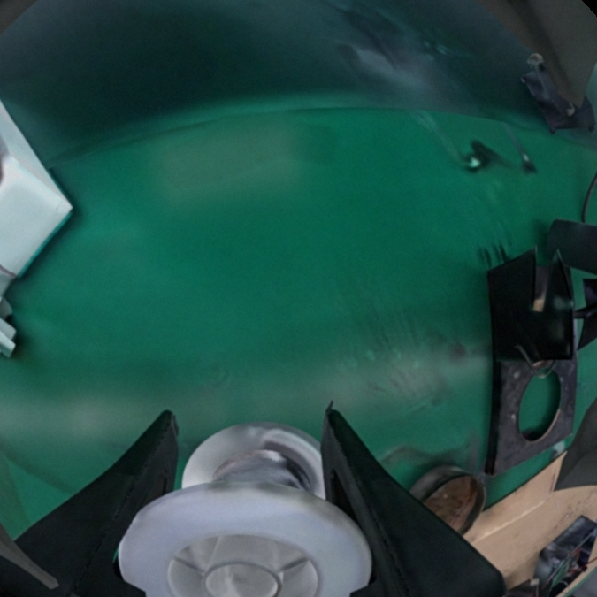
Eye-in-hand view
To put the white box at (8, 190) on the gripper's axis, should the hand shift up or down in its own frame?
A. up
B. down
A
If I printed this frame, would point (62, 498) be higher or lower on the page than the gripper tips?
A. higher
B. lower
B
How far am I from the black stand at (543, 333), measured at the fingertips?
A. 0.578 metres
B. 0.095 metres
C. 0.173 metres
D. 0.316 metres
C
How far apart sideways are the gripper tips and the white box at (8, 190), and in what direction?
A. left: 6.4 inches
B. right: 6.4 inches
A
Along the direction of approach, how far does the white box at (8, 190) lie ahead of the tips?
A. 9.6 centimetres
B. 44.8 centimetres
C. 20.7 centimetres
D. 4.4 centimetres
A
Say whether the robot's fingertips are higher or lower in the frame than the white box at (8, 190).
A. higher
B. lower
B
